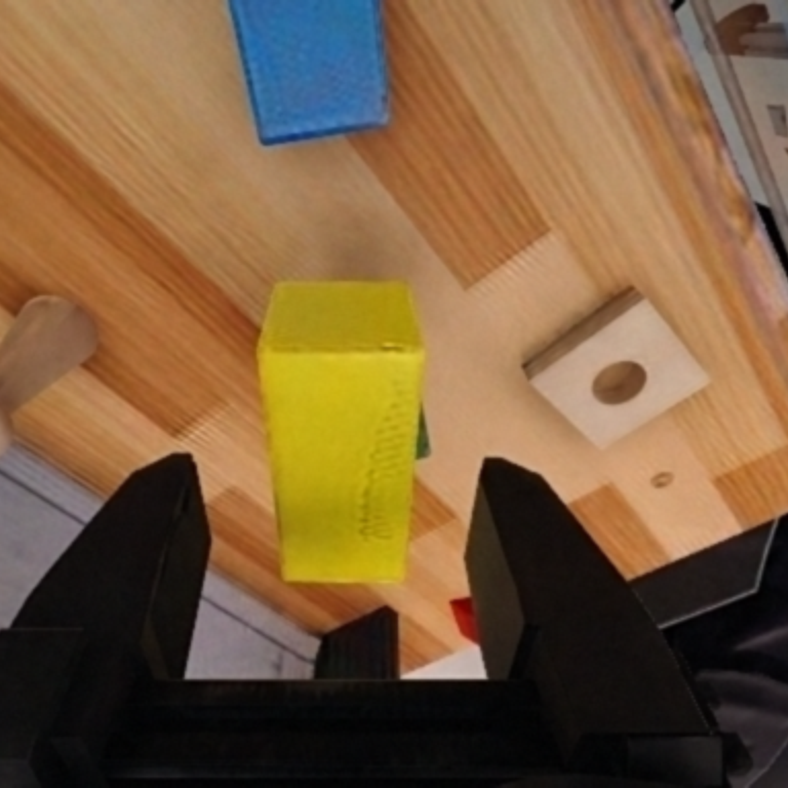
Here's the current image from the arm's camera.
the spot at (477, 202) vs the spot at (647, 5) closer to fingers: the spot at (477, 202)
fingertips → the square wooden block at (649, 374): 126 mm
